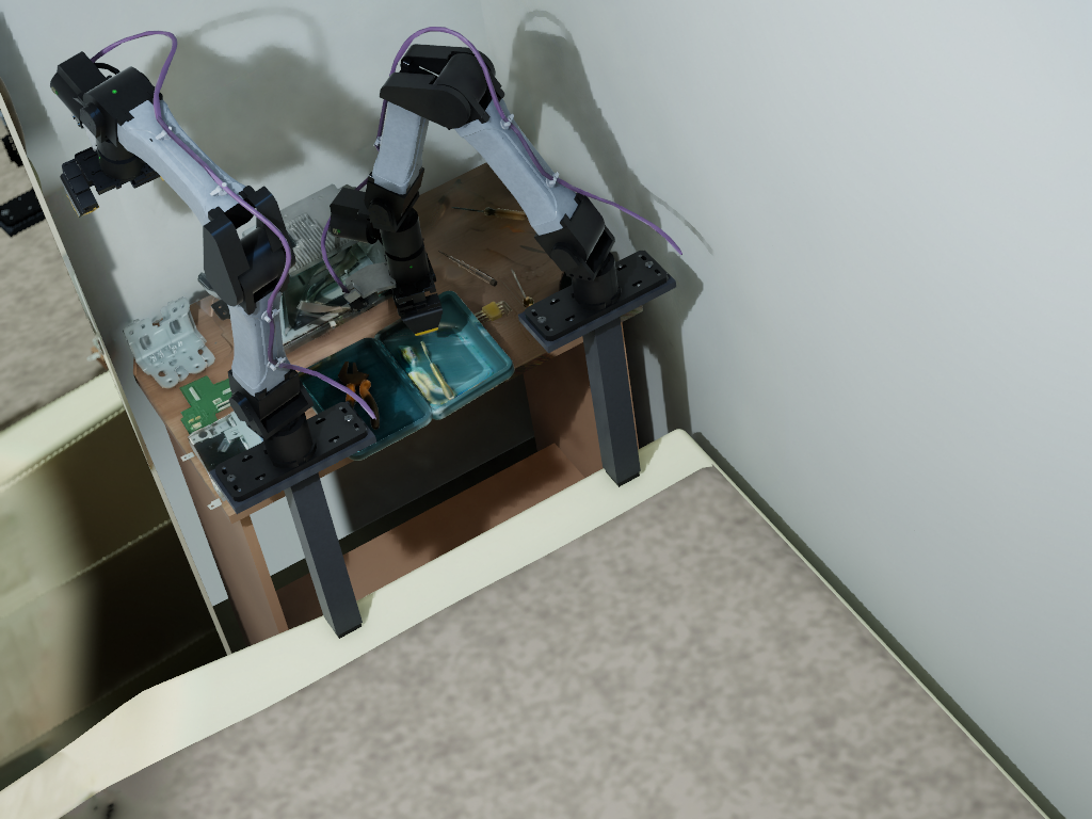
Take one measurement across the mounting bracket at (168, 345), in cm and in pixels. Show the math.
Actual size ≈ 10.0 cm
Endpoints: (136, 362), (194, 332)
Size in pixels = √((194 − 136)² + (362 − 332)²) = 65 px
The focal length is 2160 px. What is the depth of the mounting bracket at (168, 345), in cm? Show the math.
Distance = focal length × actual size ÷ size in pixels = 2160 × 10.0 ÷ 65 = 332.3 cm
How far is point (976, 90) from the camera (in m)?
2.209
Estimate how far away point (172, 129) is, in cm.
254.6
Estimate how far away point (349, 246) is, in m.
3.184
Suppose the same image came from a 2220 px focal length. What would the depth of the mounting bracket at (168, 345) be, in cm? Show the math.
Distance = focal length × actual size ÷ size in pixels = 2220 × 10.0 ÷ 65 = 341.5 cm
